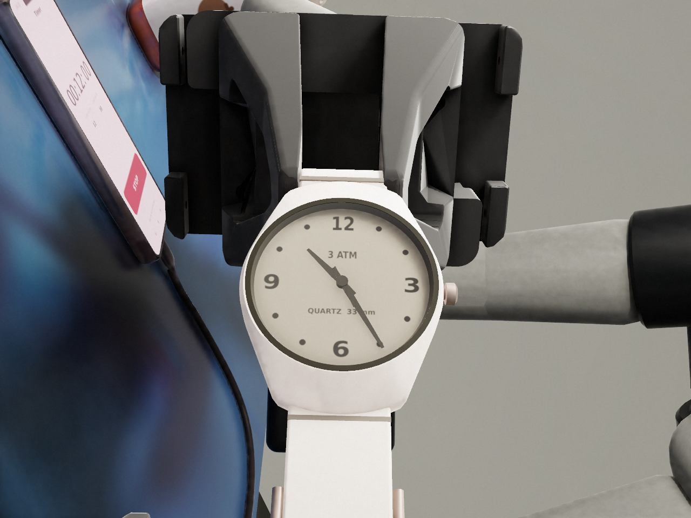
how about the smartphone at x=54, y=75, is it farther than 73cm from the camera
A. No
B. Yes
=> A. No
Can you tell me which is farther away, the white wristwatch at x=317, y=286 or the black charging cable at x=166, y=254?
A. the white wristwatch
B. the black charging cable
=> B. the black charging cable
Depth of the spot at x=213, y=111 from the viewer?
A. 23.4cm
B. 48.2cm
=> A. 23.4cm
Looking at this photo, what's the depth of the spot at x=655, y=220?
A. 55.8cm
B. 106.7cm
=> A. 55.8cm
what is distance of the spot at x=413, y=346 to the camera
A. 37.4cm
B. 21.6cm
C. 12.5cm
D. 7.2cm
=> C. 12.5cm
